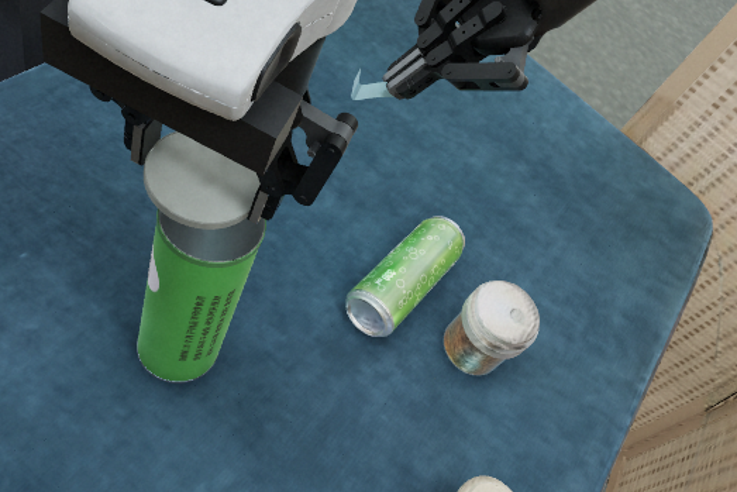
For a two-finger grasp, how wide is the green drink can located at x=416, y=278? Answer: ~5.3 cm.
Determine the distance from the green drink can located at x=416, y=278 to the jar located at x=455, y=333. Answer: ~6.8 cm.
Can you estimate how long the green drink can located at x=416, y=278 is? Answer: ~15.1 cm.
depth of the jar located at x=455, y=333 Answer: ~68.4 cm.
